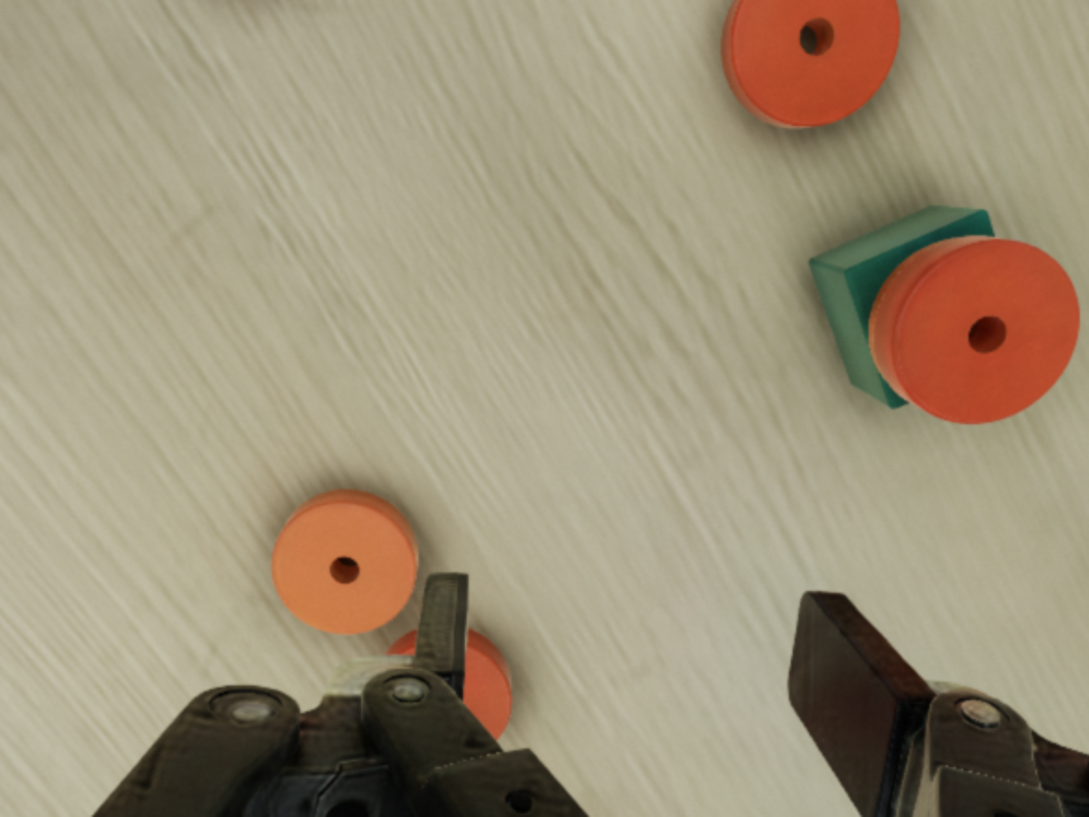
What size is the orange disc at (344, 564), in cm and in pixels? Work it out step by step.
True span ~ 3.8 cm
Edge pixels: (313, 627), (379, 496)
Span in the image = sqrt((379 - 313)**2 + (627 - 496)**2) = 147 px
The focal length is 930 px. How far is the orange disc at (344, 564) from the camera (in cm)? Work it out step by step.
Distance = focal length * true span / span in the image = 930 * 3.8 / 147 = 24.0 cm
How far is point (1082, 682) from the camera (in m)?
0.255
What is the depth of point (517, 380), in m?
0.230
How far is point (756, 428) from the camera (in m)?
0.234
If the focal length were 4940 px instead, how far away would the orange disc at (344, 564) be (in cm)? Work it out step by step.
Distance = focal length * true span / span in the image = 4940 * 3.8 / 147 = 127.7 cm
